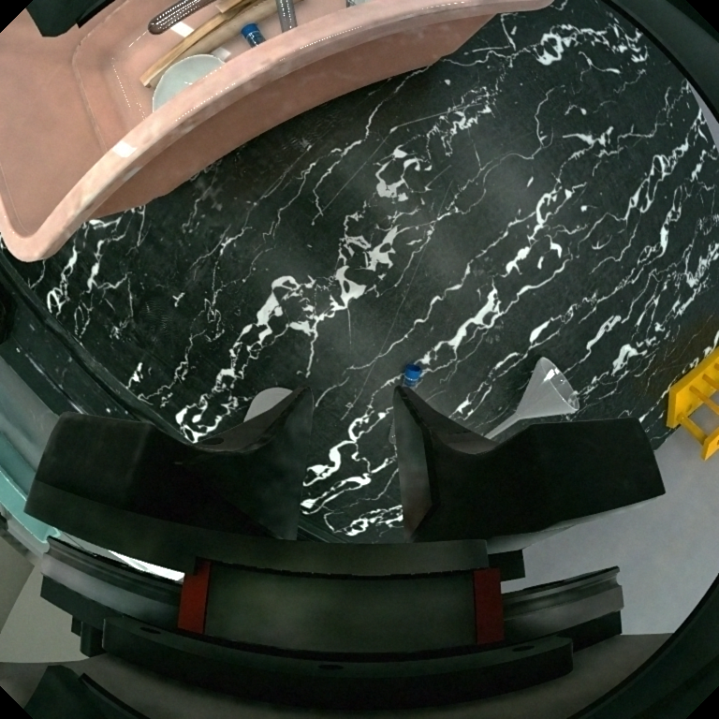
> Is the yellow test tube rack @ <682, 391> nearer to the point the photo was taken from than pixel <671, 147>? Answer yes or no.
no
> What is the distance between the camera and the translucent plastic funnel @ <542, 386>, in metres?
Estimated at 0.258 metres.
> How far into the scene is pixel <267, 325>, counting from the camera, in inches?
About 10.8 inches from the camera.
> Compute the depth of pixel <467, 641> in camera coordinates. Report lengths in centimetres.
It's 2.2 centimetres away.
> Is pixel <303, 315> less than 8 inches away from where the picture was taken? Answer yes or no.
no
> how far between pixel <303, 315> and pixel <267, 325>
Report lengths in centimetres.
About 3.3 centimetres.
